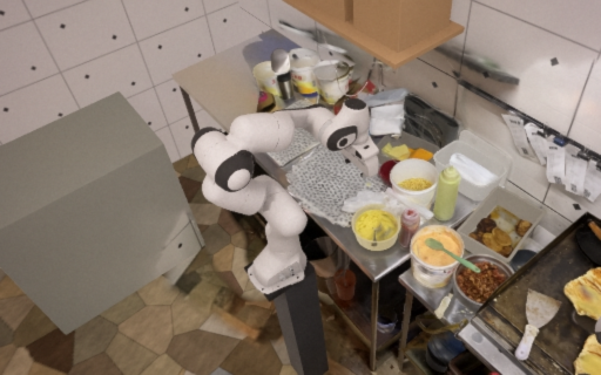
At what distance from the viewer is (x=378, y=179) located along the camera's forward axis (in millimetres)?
2111

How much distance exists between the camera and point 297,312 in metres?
1.99

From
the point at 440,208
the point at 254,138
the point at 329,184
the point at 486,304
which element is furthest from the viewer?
the point at 329,184

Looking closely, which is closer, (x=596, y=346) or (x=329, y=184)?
(x=596, y=346)

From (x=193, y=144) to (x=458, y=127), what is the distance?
116.9 centimetres

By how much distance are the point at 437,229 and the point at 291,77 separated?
1.12 metres

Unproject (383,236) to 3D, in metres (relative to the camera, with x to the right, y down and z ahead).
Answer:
(0.316, 0.186, 1.909)

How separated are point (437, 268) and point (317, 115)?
0.67 metres

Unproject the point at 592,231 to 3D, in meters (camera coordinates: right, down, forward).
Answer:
(0.964, 0.145, 1.652)

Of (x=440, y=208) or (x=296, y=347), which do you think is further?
(x=296, y=347)

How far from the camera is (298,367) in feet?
7.97

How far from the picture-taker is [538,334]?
4.748 ft

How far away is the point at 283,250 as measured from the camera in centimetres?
171.2

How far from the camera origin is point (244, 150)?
1.30m

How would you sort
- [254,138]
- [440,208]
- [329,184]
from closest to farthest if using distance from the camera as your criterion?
1. [254,138]
2. [440,208]
3. [329,184]

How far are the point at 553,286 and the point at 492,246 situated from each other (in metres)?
0.37

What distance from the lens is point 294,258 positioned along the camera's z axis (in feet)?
5.77

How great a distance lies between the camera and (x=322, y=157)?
2.23 m

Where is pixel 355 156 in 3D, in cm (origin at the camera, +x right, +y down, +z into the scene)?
(18.3, -10.4, 167.9)

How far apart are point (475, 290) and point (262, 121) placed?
100.9 cm

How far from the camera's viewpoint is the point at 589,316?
4.815 ft

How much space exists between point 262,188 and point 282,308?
0.73 m

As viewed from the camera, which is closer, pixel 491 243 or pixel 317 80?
pixel 491 243
